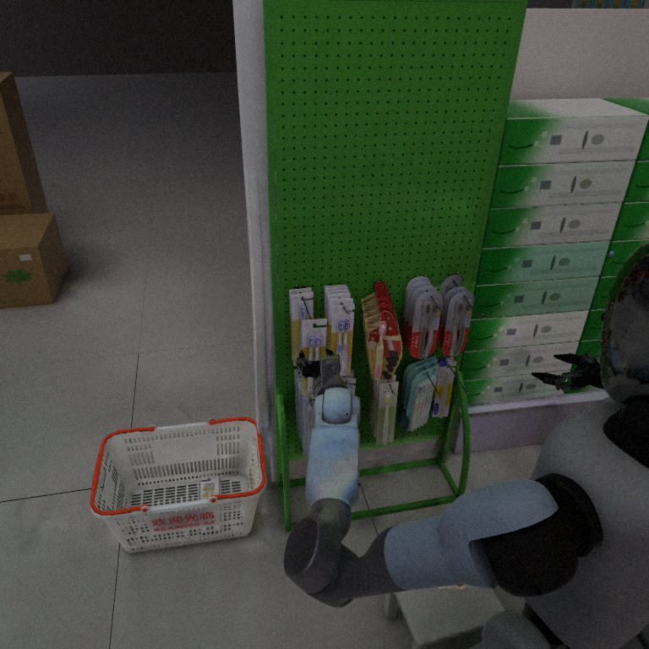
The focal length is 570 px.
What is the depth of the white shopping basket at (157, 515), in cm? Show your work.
Actual size ≈ 51.0 cm
Opposite edges: (90, 496), (266, 471)
Apparent size = sqrt((266 - 90)^2 + (496 - 471)^2) = 178 px
Depth = focal length * actual size / apparent size = 570 * 51.0 / 178 = 163.3 cm
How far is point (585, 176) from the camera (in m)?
1.600
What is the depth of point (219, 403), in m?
2.347
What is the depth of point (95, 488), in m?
1.653
